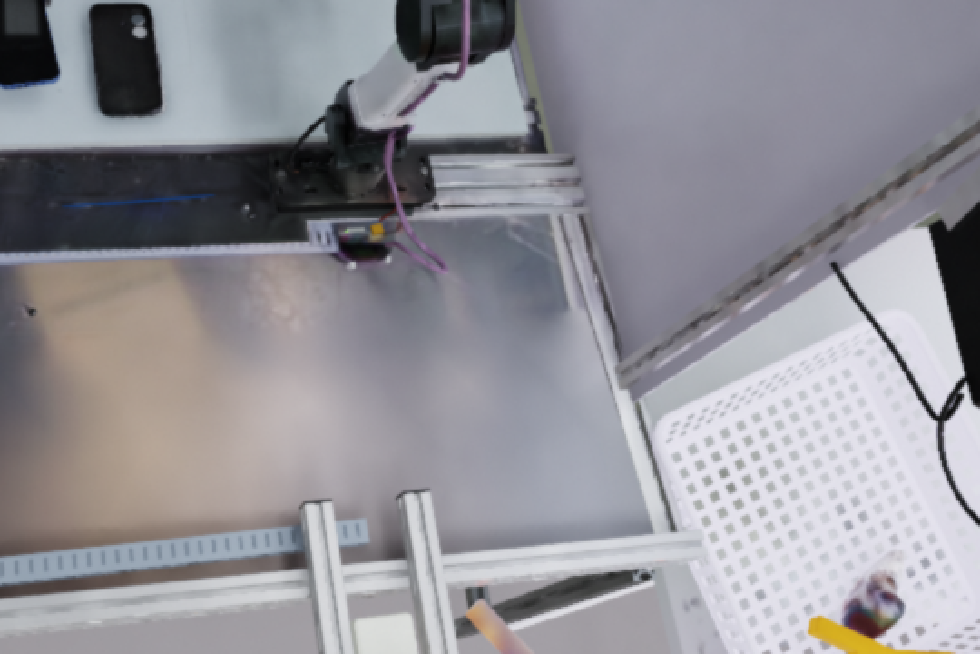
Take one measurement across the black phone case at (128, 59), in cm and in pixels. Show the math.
Real span ≈ 7.6 cm
Edges: (94, 63), (157, 56)
Apparent span = √((157 − 94)² + (63 − 56)²) = 63 px
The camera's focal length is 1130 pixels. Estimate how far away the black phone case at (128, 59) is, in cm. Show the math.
Distance from the camera = focal length × real span ÷ apparent span = 1130 × 7.6 ÷ 63 = 136.3 cm
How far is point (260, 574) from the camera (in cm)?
115.6
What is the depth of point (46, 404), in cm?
120.8
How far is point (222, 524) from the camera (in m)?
1.203
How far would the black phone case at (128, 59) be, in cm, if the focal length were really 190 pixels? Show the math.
Distance from the camera = focal length × real span ÷ apparent span = 190 × 7.6 ÷ 63 = 22.9 cm
